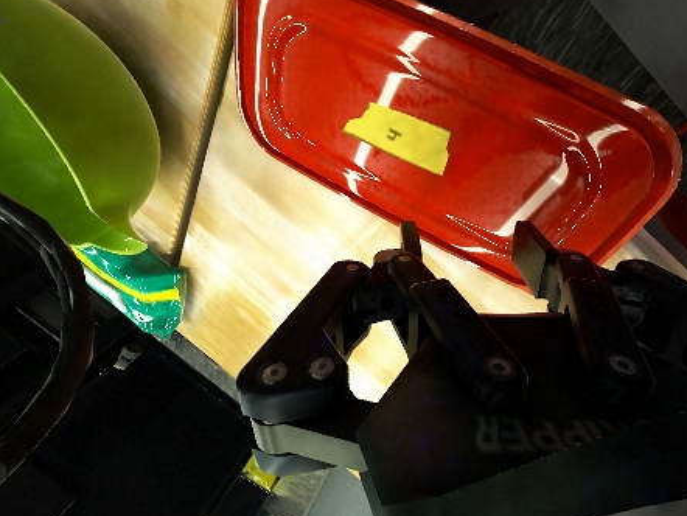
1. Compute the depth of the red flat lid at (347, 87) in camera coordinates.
roughly 6.8 in
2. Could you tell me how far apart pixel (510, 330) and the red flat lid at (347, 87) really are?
roughly 5.8 in
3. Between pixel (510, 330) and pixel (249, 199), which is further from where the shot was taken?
pixel (249, 199)
